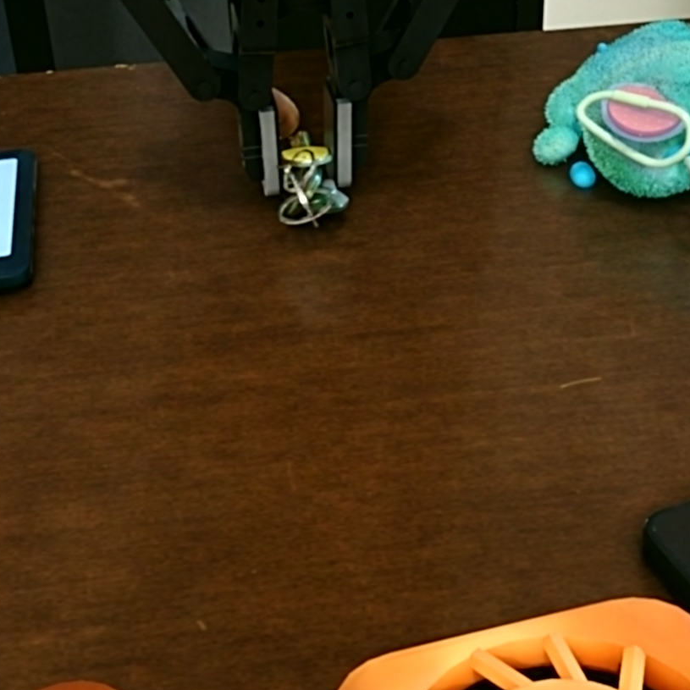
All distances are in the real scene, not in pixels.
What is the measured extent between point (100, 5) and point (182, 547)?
1.037 m

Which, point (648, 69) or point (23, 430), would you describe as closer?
point (23, 430)

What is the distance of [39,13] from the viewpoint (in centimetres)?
196.0

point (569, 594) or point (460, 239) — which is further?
point (460, 239)

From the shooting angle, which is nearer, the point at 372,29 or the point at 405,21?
the point at 405,21

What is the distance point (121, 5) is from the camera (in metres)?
1.322

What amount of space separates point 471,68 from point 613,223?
0.155 meters

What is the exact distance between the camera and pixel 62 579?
0.372 m

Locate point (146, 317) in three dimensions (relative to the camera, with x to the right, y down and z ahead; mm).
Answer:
(-69, -9, 479)

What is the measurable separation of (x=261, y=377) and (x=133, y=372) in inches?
1.67

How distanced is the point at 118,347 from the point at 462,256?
13.0cm

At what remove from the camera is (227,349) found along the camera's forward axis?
0.461 metres

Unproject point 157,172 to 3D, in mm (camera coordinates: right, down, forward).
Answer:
(-77, -71, 570)

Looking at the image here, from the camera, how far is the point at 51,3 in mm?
1337

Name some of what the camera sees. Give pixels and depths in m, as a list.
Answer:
- keys [321, 202]: 0.514 m
- teal plush keychain [665, 118]: 0.496 m

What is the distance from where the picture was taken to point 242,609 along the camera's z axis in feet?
1.181

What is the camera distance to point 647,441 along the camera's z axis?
0.412 metres

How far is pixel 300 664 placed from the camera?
34.4 centimetres
